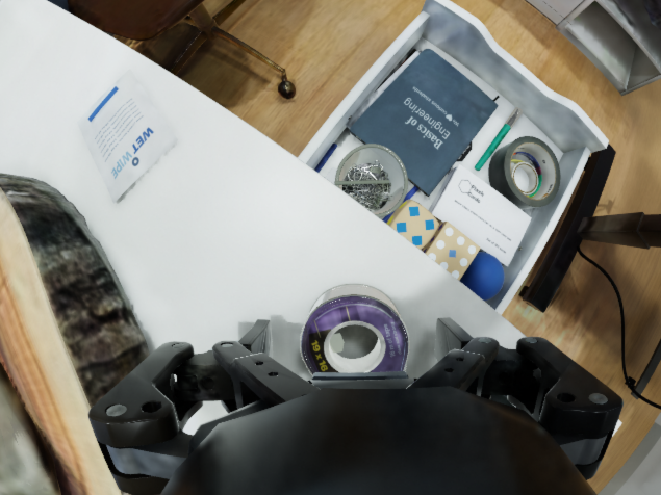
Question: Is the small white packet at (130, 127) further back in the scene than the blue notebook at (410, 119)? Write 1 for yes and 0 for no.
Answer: 0

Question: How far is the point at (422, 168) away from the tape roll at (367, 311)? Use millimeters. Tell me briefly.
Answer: That's roughly 287 mm.

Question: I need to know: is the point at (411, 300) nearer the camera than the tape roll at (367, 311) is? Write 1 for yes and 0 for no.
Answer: 0

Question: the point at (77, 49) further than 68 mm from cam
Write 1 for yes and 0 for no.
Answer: 1

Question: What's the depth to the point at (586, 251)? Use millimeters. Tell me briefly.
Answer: Somewhere near 879 mm.

